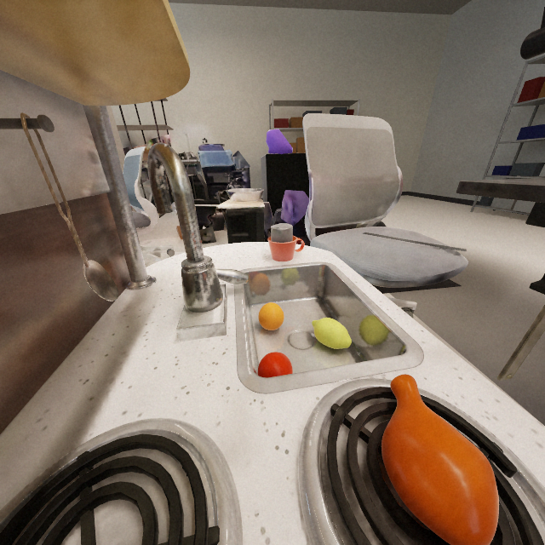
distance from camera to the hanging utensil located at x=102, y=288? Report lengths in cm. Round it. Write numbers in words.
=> Twenty centimetres.
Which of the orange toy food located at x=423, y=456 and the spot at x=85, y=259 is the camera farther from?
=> The spot at x=85, y=259.
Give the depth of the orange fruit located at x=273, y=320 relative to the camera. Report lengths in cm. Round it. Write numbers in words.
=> Thirty-three centimetres.
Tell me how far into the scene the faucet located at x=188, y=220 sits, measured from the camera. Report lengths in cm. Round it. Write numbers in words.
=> Twenty-two centimetres.
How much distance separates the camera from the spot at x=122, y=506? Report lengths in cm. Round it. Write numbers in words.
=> Twelve centimetres.
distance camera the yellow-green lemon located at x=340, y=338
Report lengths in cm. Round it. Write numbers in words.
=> Twenty-nine centimetres.
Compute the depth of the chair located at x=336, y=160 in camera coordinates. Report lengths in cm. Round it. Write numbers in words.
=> Eighty-nine centimetres.
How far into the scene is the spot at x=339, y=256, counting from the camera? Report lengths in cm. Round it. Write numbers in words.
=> Seventy-three centimetres.
